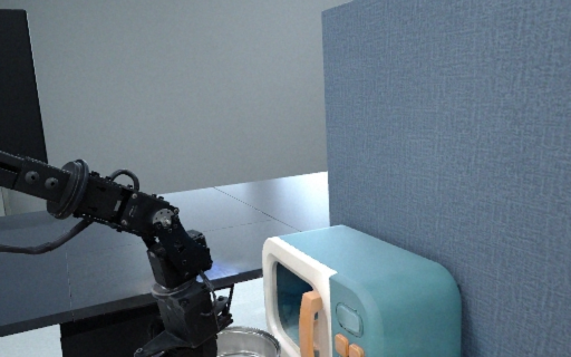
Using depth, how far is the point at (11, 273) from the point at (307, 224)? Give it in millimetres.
541 mm.

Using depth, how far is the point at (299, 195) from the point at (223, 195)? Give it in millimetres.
215 mm.

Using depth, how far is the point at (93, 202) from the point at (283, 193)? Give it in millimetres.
963 mm.

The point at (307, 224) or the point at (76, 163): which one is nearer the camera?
The point at (76, 163).

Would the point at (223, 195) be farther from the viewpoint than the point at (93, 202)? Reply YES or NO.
YES.

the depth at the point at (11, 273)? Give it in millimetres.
800 mm.

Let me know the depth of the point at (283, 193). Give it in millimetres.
1315 mm.

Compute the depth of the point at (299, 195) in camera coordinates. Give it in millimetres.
1276 mm.

